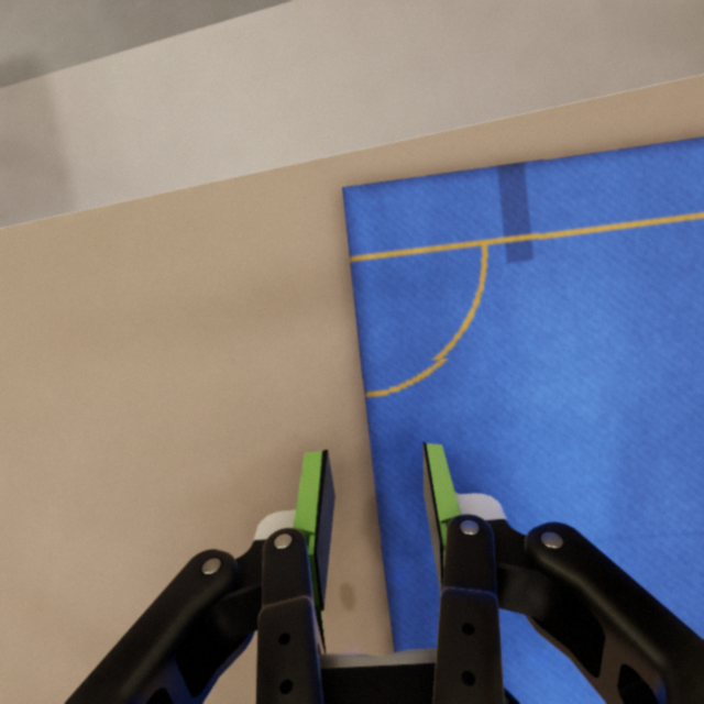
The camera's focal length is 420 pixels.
Say the depth of the surface at (146,617). 9.9 cm, roughly.
Does the surface at (3,626) lie beyond 40 cm of the camera? No.
i need the depth for the surface at (662,213) Depth: 16.5 cm.
From the camera, how far is the surface at (667,295)? The depth is 16.6 cm.
Can you tell if the surface at (371,444) is closer to the camera than the surface at (392,679)? No.
I'm checking: the surface at (405,103) further than 150 cm from the camera? No.
